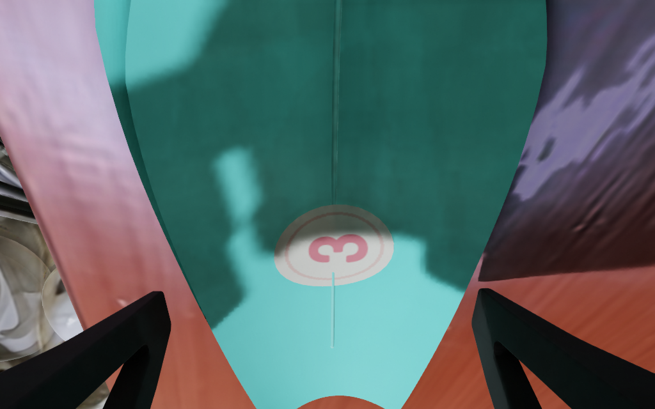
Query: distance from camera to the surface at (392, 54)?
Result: ~7.6 cm
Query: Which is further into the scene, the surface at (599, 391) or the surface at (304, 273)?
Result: the surface at (304, 273)
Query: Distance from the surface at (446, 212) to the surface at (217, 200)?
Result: ~5.5 cm
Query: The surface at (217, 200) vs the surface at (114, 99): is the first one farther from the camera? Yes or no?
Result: yes
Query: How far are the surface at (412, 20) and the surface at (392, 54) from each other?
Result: ~0.7 cm
